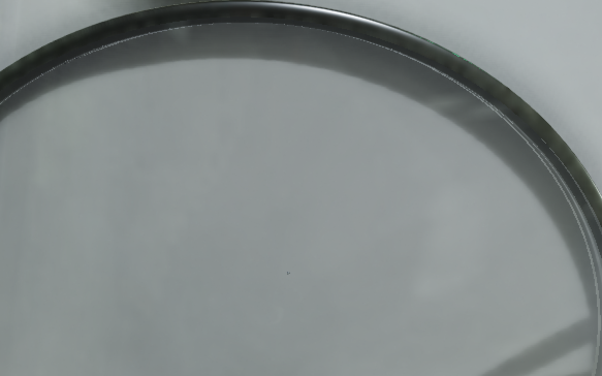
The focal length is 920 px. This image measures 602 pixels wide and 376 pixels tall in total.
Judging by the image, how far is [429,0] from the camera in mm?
199

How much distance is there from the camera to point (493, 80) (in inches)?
7.70

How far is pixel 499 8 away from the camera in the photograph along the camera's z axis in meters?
0.200

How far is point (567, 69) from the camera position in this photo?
0.674ft

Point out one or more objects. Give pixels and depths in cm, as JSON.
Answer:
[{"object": "clear glass lid", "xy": [296, 206], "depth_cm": 19.2}]
